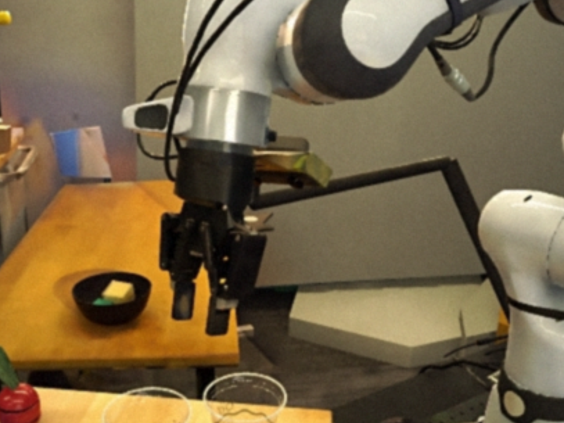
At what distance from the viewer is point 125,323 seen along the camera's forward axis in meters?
1.361

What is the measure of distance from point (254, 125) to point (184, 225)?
11.8 cm

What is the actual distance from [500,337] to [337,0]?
0.765m

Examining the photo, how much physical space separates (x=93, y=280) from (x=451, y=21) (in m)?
1.127

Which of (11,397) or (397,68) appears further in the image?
(11,397)

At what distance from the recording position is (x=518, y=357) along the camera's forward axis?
81.3 cm

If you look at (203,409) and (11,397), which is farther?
(203,409)

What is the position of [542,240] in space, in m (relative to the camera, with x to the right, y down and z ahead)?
(0.323, 0.036, 0.758)

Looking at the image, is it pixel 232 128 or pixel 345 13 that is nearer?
pixel 345 13

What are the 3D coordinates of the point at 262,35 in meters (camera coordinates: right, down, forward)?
(-0.017, -0.155, 0.549)

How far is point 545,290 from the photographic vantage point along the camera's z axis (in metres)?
0.797

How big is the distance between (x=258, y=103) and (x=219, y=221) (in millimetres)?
112

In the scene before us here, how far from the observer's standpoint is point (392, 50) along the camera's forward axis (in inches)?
19.44

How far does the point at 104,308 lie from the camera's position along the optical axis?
1305 mm

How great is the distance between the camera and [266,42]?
0.554 meters

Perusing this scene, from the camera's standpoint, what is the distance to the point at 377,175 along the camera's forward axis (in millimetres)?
1110

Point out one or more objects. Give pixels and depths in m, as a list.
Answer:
- clear plastic cup [237, 407]: 0.741 m
- black bowl [126, 311]: 1.328 m

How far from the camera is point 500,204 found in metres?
0.819
